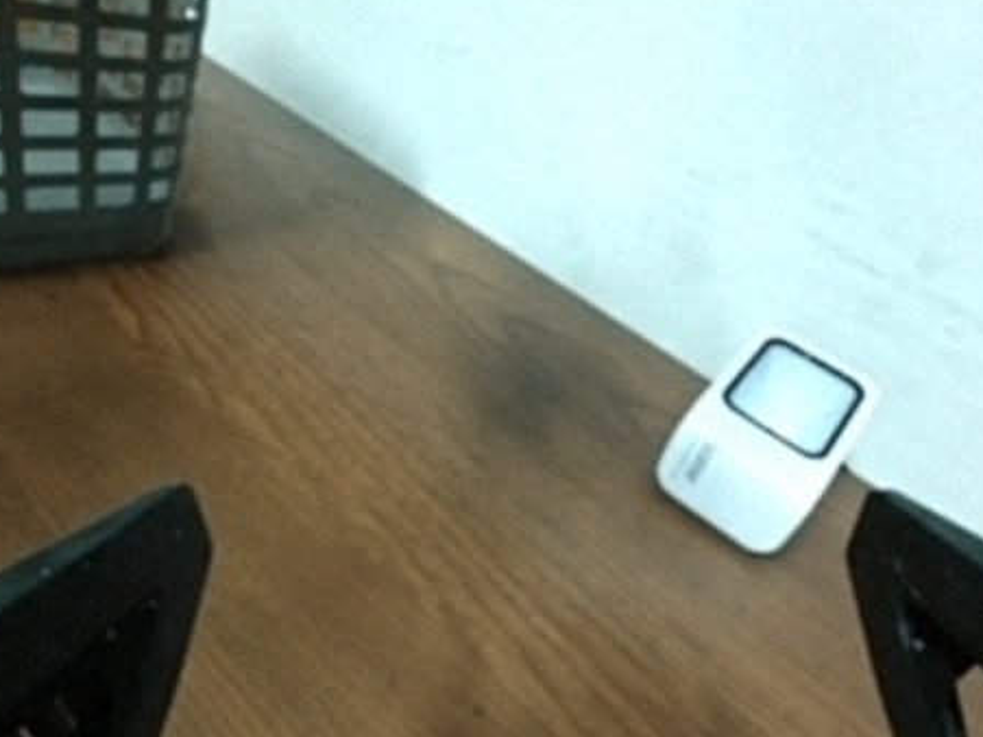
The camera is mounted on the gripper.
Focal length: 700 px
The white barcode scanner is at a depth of 44.1 cm.
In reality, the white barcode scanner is 8.8 cm wide.
